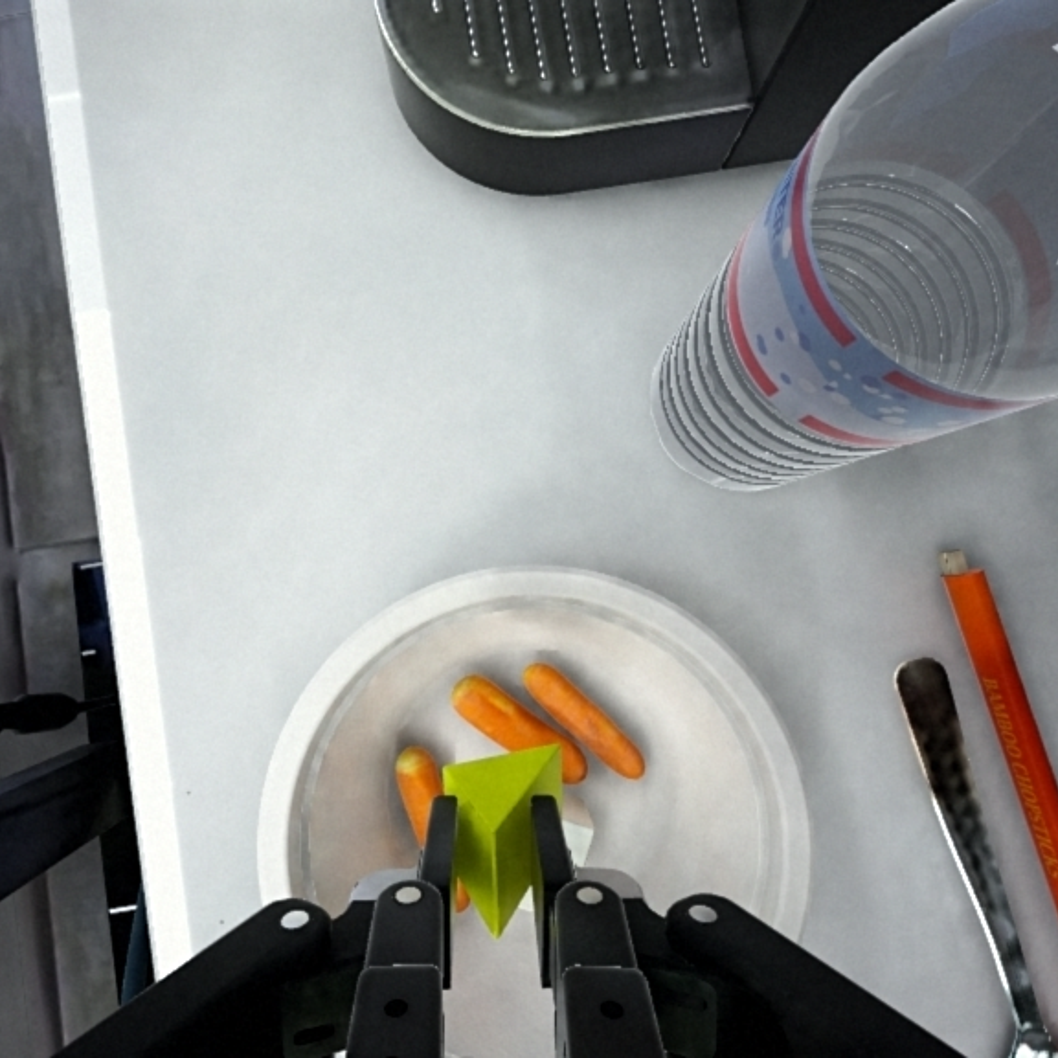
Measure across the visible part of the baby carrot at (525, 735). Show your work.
True span ≈ 5.4 cm
Edges: (455, 685), (584, 778)
Span in pixels = √((584 − 455)² + (778 − 685)²) = 159 px
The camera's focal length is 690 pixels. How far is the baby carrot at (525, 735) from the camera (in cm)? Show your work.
Distance from the camera = focal length × true span ÷ span in pixels = 690 × 5.4 ÷ 159 = 23.4 cm
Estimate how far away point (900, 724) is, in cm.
24.9
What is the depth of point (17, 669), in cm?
110.9
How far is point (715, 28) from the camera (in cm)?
22.7
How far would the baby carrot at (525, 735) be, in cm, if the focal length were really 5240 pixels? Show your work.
Distance from the camera = focal length × true span ÷ span in pixels = 5240 × 5.4 ÷ 159 = 178.0 cm
